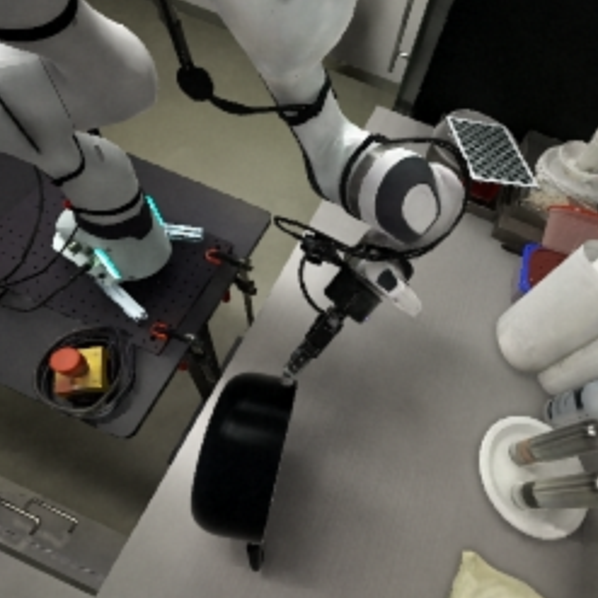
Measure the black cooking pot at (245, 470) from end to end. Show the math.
Actual size ~ 21.8 cm
Edges: (225, 536), (256, 373)
Size in the image = sqrt((256 - 225)**2 + (536 - 373)**2) = 166 px
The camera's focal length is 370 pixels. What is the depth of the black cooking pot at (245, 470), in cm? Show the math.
Depth = focal length * actual size / size in the image = 370 * 21.8 / 166 = 48.6 cm
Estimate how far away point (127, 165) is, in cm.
58.2
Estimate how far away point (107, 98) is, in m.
0.460
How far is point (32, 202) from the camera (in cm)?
82.5
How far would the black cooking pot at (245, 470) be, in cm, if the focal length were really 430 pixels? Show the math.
Depth = focal length * actual size / size in the image = 430 * 21.8 / 166 = 56.5 cm
